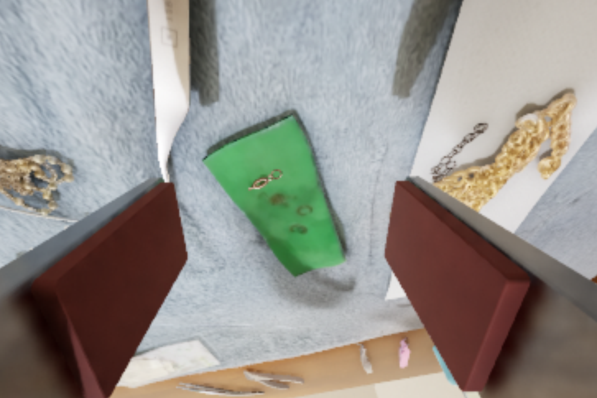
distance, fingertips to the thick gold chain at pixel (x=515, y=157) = 10 centimeters.
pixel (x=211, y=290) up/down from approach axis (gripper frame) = Down by 7 centimeters.
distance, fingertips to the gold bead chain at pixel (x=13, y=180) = 10 centimeters.
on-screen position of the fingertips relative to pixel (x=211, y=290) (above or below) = Above.
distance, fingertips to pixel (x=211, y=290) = 11 centimeters.
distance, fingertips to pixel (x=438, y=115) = 7 centimeters.
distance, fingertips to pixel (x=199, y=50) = 6 centimeters.
